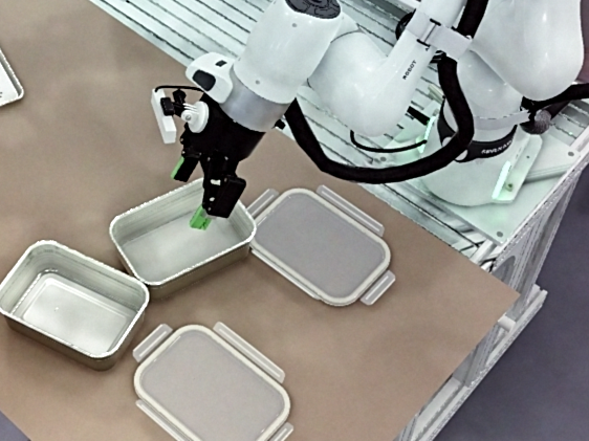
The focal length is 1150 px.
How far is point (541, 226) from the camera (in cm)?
197.7
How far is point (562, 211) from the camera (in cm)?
215.0
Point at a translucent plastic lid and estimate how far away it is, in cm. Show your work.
Position in the image: (240, 401)
Opposite edges: (134, 381), (282, 381)
Apparent size = 282 − 134 = 148 px
Actual size ≈ 19.3 cm
Depth = focal length × actual size / apparent size = 1150 × 19.3 / 148 = 150.0 cm
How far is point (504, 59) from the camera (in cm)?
156.7
